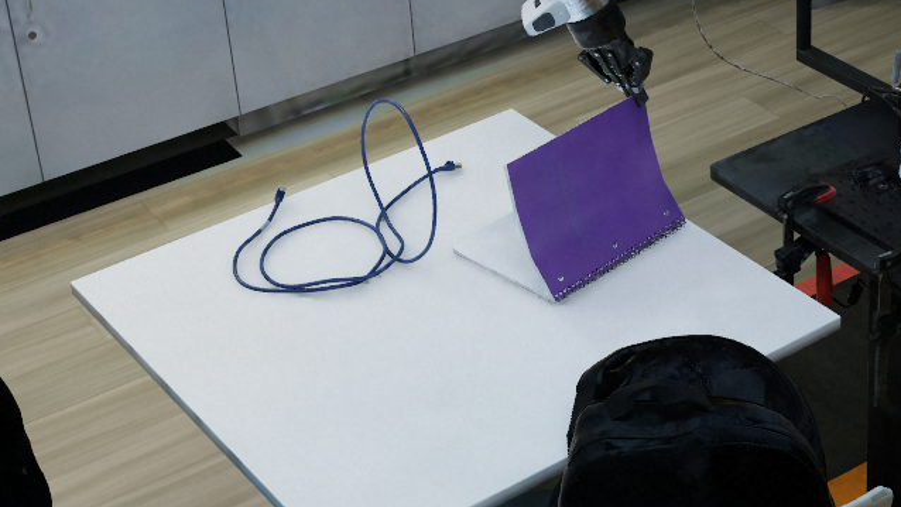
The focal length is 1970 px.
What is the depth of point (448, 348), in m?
2.58
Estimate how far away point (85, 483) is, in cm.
350.2
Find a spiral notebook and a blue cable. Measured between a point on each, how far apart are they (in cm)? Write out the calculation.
Spiral notebook: pixel (602, 170), depth: about 272.9 cm
Blue cable: pixel (372, 274), depth: about 271.5 cm
Offset in the image plane: about 34.9 cm
Depth offset = 272.9 - 271.5 = 1.4 cm
Total distance = sqrt(offset in the image plane^2 + depth offset^2) = sqrt(34.9^2 + 1.4^2) = 34.9 cm
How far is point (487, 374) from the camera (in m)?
2.52
